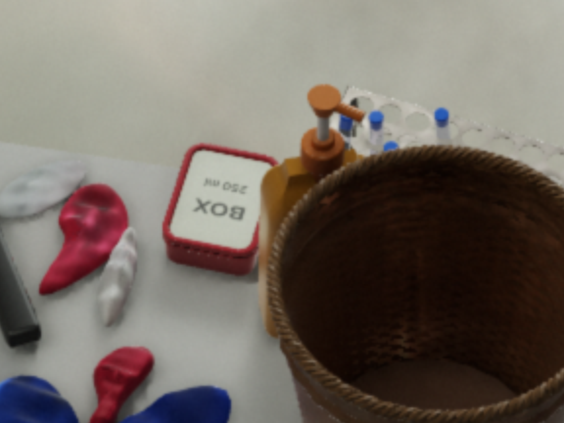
Q: How far does the camera sit from the woven basket at x=510, y=304 (feet)? Tell me briefly.
A: 13.2 feet from the camera.
Q: Using depth, how far is the spot at pixel x=177, y=140 from the woven basket at x=510, y=304 (feet)? Tell me briefly.
A: About 1.3 feet apart.
Q: What's the depth of the spot at pixel x=177, y=140 in this frame (feet)? Tell me briefly.
A: The camera is 14.0 feet from the spot at pixel x=177, y=140.
Q: Judging from the image, how far is the spot at pixel x=539, y=355 from the spot at pixel x=431, y=210 (feet)? Tell me briefly.
A: Around 0.5 feet, point to point.
Q: Need depth of the spot at pixel x=228, y=63 from the camera. Give it in feet. Tell me briefly.
A: Its depth is about 14.1 feet.
Q: The spot at pixel x=177, y=22 to the spot at pixel x=406, y=279, how far (feet)? Tell me briefly.
A: Looks like 1.4 feet.
Q: I want to know how far the spot at pixel x=406, y=279 is from the camera. Give it in feet. Tell me briefly.
A: Maybe 13.2 feet.
Q: From the camera's point of view, is the spot at pixel x=431, y=210 more than 30 feet away?
A: no
